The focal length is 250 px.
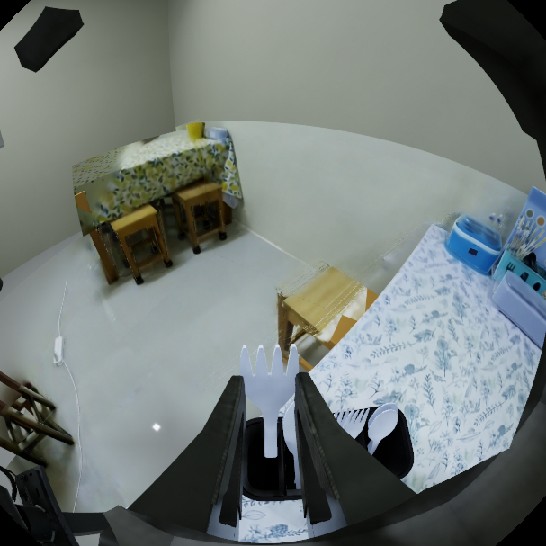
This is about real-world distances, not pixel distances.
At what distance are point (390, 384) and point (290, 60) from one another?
4.701ft

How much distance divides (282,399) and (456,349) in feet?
1.610

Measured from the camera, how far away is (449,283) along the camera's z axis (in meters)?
0.542

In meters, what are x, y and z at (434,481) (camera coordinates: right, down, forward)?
(0.248, 0.321, 0.224)

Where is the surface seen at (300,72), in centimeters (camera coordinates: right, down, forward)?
(14.8, -102.1, 96.3)

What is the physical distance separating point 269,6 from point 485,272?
163.8cm

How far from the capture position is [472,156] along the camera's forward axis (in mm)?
632

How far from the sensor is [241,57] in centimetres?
114.2

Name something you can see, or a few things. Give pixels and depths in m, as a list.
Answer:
- blue container (482, 254): 0.562 m
- white spoon (378, 425): 0.216 m
- high stool (46, 431): 0.570 m

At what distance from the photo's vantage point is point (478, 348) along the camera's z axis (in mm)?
394

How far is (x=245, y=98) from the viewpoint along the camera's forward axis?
4.356ft

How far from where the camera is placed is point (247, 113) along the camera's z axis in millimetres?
1387

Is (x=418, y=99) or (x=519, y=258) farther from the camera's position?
(x=418, y=99)

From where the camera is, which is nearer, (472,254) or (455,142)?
(472,254)

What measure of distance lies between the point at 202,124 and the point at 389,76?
1.239 metres

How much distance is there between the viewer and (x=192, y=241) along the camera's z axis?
1.760 metres

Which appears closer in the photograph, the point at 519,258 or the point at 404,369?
the point at 404,369

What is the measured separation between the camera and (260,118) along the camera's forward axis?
133.4cm
